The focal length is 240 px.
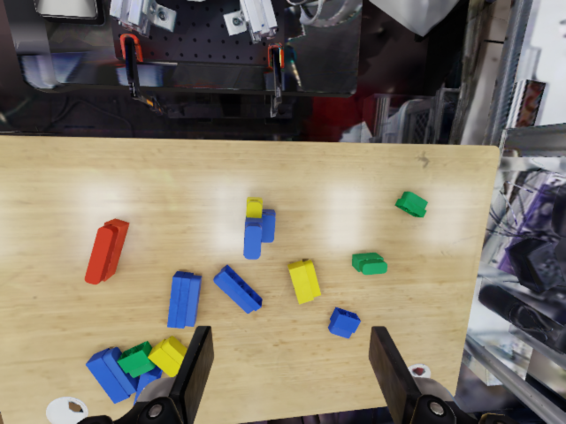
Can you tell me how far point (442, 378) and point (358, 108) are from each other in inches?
47.59

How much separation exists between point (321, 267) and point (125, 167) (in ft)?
1.62

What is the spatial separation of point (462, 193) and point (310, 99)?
2.960ft

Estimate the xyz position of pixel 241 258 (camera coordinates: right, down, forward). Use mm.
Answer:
(-98, 111, 574)

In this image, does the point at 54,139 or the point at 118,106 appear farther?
the point at 118,106

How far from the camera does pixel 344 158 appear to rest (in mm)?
555

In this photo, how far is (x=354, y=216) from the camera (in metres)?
0.59

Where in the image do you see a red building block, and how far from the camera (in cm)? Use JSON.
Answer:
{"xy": [106, 253], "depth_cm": 47.8}

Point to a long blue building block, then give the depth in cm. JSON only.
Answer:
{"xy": [249, 299], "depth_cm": 56.2}

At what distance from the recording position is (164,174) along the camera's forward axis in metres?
0.52

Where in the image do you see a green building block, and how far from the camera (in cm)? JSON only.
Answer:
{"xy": [417, 205], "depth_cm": 56.9}

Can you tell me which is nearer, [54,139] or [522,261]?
[54,139]

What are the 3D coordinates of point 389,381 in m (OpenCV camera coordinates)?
(0.047, 0.075, 0.107)

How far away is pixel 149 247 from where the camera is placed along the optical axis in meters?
0.54

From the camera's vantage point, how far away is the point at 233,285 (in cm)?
55.1

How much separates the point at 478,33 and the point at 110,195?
3.927ft

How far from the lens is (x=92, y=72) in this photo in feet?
1.45

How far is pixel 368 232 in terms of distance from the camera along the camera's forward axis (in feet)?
1.97

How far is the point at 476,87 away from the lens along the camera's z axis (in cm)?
81.8

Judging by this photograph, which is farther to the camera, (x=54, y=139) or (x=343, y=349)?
(x=343, y=349)
